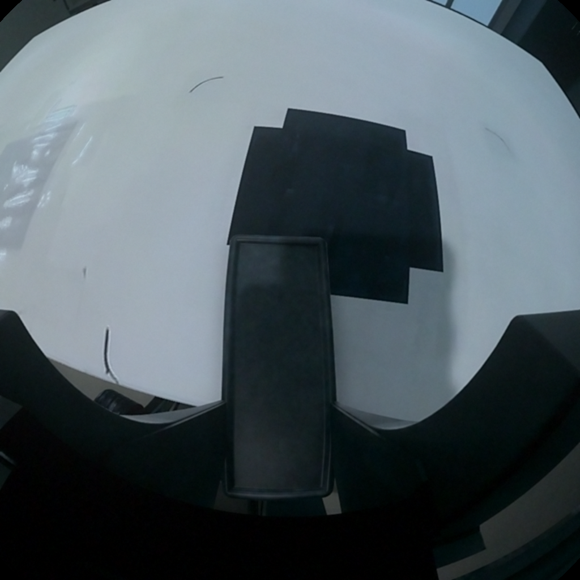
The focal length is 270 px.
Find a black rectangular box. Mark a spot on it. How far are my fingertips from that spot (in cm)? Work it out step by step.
Where the fingertips would meet: pixel (277, 407), depth ≈ 12.2 cm
Black rectangular box: pixel (258, 309), depth ≈ 12.3 cm
Ahead = object depth − fingertip depth = 12.3 − 12.2 = 0.1 cm
Right of the fingertips ≈ -0.8 cm
Down from the fingertips ≈ -4.7 cm
Total distance = √(ahead² + right² + down²) = √(0.1² + (-0.8)² + (-4.7)²) = 4.8 cm
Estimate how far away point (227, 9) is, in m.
0.240
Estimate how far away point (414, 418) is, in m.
0.146
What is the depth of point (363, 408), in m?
0.147
